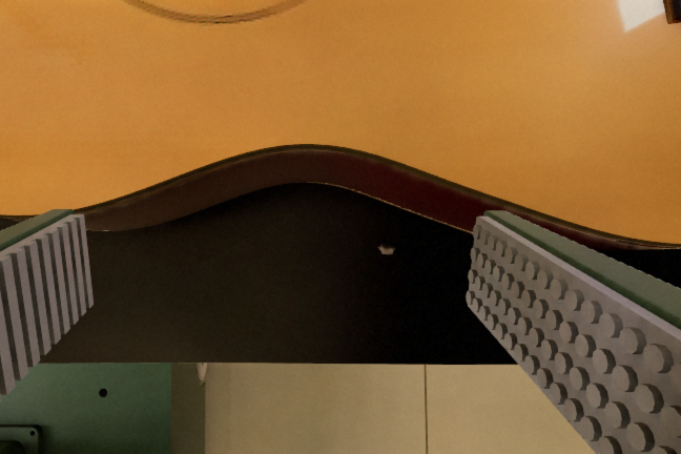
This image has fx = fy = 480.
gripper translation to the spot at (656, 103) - 0.13m right, then 0.03m up, then 0.06m forward.
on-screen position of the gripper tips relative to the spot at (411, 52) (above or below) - Below.
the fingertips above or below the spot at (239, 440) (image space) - Above.
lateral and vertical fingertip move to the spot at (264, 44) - 0.01m left, then 0.06m up.
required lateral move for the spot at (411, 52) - Right.
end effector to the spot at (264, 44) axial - 0.07m.
